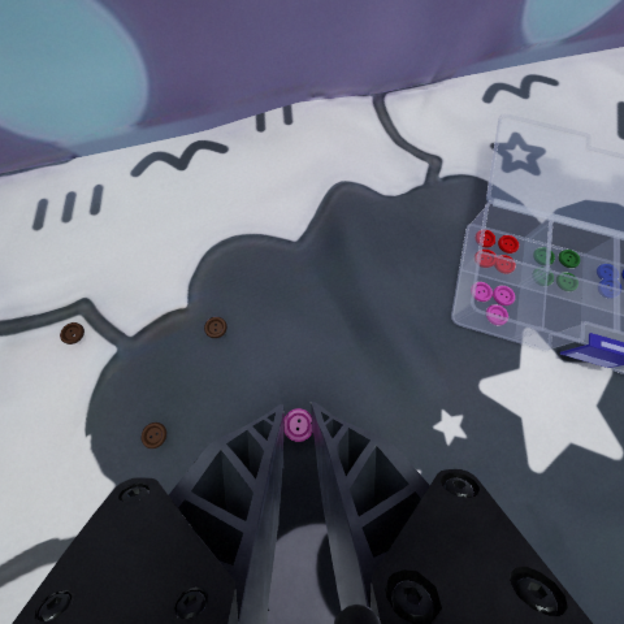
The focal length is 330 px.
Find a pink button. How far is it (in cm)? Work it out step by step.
Pixel: (306, 423)
Opposite edges: (297, 408), (297, 441)
Apparent size = 441 - 408 = 33 px
Physical size ≈ 1.1 cm
Depth = focal length * physical size / apparent size = 330 * 1.1 / 33 = 11.0 cm
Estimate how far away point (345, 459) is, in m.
0.089
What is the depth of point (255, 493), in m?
0.064
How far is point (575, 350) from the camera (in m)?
0.156
